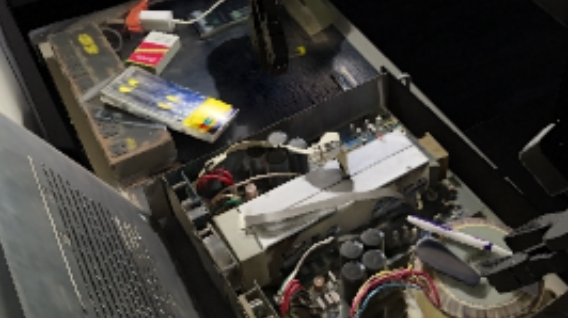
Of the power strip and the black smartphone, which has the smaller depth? The power strip
